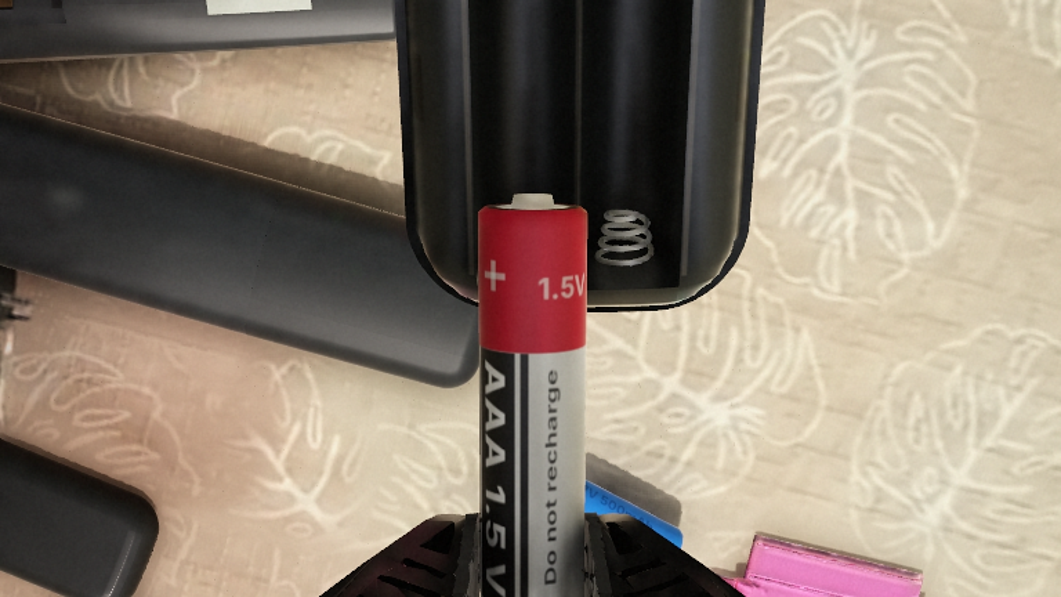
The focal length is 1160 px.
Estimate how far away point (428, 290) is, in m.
0.339
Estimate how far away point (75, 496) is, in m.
0.356
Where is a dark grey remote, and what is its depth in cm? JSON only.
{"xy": [125, 249], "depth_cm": 33.8}
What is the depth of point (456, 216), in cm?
12.4
